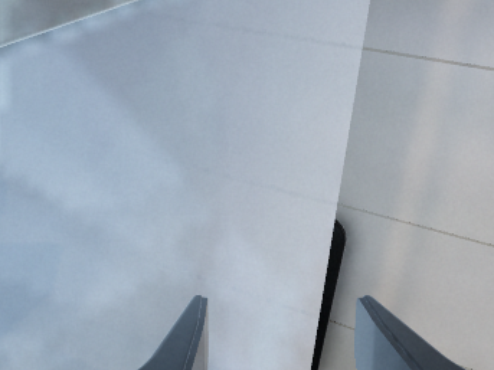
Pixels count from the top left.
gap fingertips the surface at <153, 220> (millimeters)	35
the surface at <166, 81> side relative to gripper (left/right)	left
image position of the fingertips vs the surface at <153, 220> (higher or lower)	lower
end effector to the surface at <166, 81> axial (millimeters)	9
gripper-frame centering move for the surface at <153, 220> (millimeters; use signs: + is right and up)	-26, 18
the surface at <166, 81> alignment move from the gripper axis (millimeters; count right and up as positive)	-22, 47
